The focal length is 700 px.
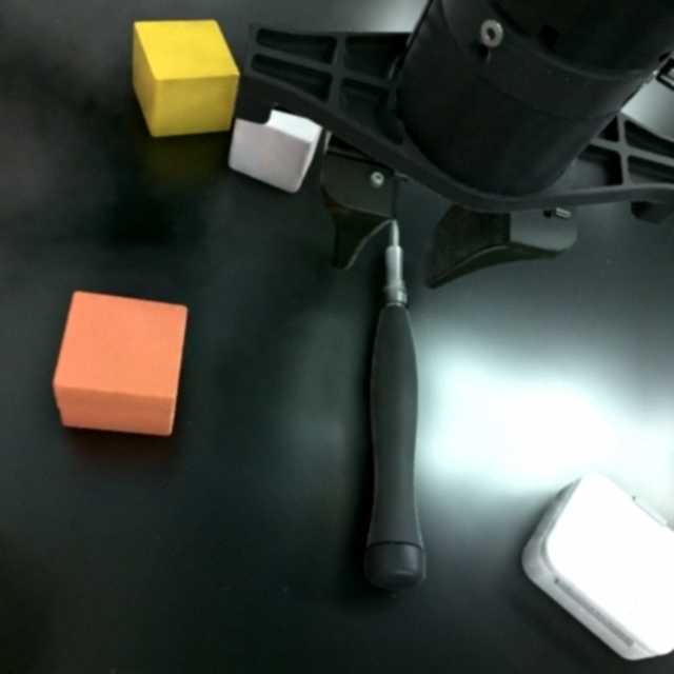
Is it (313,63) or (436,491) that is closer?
(313,63)

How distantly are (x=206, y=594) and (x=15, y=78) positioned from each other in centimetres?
22.8

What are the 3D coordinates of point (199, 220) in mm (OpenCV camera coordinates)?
(-56, -47, 285)

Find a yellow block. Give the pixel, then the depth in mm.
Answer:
(193, 60), 286 mm

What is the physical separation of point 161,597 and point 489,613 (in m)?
0.107

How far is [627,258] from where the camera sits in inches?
13.40

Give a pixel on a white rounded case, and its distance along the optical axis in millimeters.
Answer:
(601, 548), 236 millimeters

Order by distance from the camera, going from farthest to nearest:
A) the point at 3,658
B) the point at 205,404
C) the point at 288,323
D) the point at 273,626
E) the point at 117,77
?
1. the point at 117,77
2. the point at 288,323
3. the point at 205,404
4. the point at 273,626
5. the point at 3,658

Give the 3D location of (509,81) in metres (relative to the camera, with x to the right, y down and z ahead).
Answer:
(0.040, -0.059, 0.162)

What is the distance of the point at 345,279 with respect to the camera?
289mm

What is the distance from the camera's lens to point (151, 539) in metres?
0.218

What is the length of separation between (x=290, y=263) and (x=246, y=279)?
2.0 centimetres

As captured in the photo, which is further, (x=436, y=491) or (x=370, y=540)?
(x=436, y=491)

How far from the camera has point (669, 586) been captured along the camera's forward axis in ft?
0.775

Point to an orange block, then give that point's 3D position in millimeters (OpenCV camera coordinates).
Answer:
(104, 371), at (-69, 10, 207)

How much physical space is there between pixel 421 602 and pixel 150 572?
88 mm

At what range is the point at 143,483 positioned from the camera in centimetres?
22.6

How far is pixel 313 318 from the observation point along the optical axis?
27.5cm

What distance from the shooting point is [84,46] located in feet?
1.041

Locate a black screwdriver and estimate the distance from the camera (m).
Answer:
(392, 530), 0.221 m

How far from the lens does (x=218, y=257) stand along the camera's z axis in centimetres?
27.8
